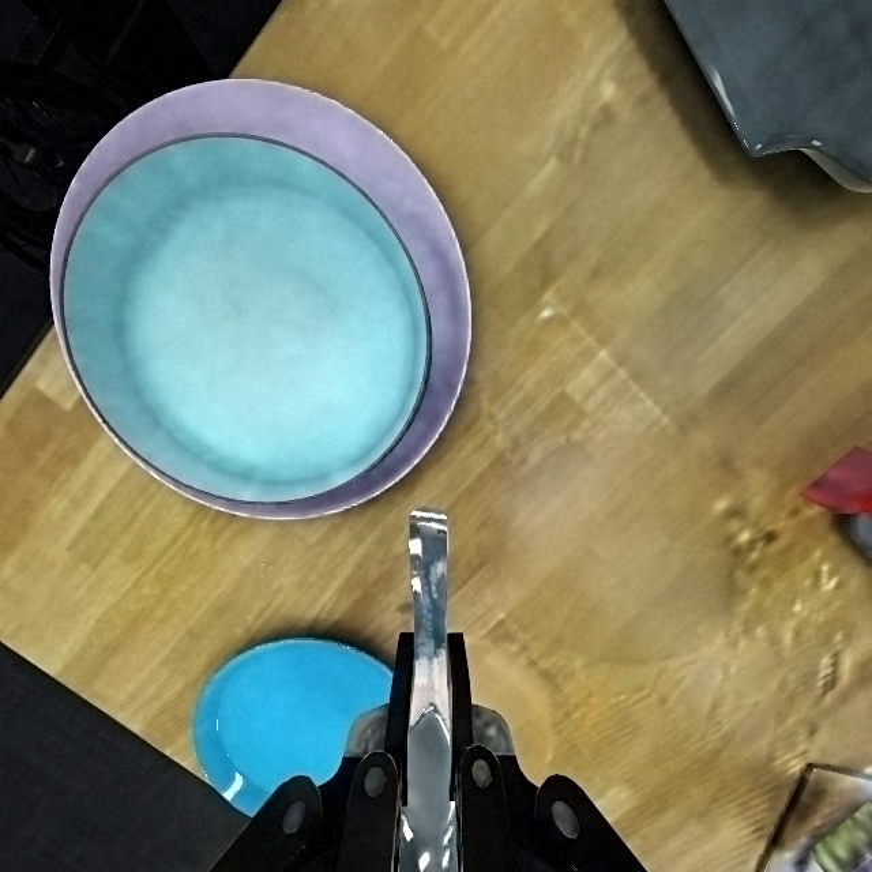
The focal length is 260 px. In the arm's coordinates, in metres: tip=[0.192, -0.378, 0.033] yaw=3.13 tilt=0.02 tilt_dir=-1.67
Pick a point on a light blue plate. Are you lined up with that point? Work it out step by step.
Light blue plate: at (229, 293)
Where the gripper would land: (432, 546)
Offset right in the image ≈ -0.117 m
Offset up in the image ≈ 0.170 m
Image right, in the arm's axes = (cos(yaw), sin(yaw)) = (cos(3.13), sin(3.13)) = (-1.000, 0.012)
Image up, in the arm's axes = (-sin(yaw), cos(yaw)) = (-0.012, -1.000)
Move = offset right × image right + offset up × image up = -0.117 × (-1.000, 0.012) + 0.170 × (-0.012, -1.000) = (0.115, -0.171) m
New position = tip + move = (0.192, -0.378) + (0.115, -0.171) = (0.307, -0.549) m
Length of the move = √(0.115² + (-0.171)²) = 0.206 m
Lined up (within 0.02 m)? 0.206 ≥ 0.02, so no
